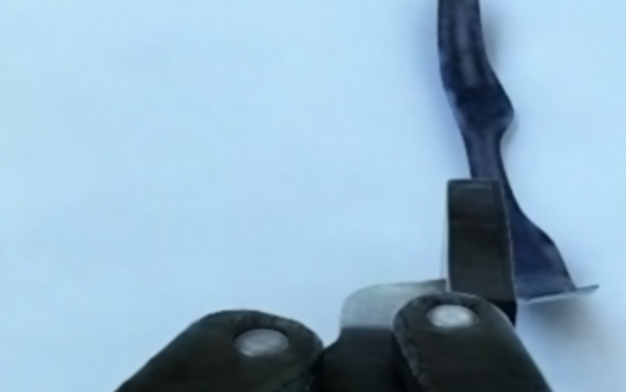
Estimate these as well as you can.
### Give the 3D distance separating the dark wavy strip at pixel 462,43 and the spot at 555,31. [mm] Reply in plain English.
I'd say 24 mm.

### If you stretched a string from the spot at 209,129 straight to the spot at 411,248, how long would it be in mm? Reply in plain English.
Looks like 51 mm.

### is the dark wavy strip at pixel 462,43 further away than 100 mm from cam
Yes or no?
yes

